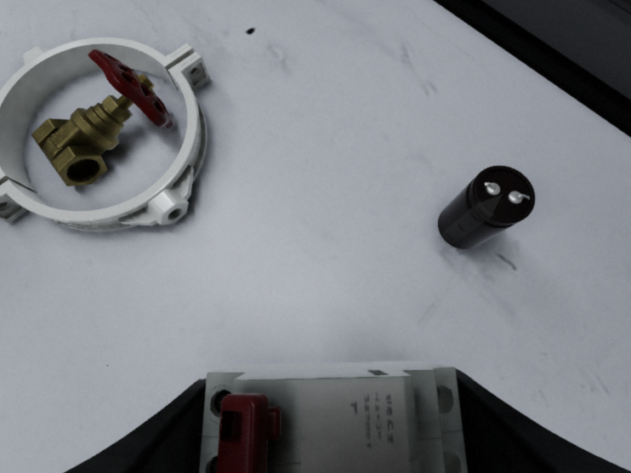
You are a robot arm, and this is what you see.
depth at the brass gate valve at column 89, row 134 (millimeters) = 191
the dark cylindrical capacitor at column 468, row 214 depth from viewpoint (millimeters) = 164
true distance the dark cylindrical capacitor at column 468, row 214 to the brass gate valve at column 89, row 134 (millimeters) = 204
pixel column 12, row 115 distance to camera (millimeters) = 210
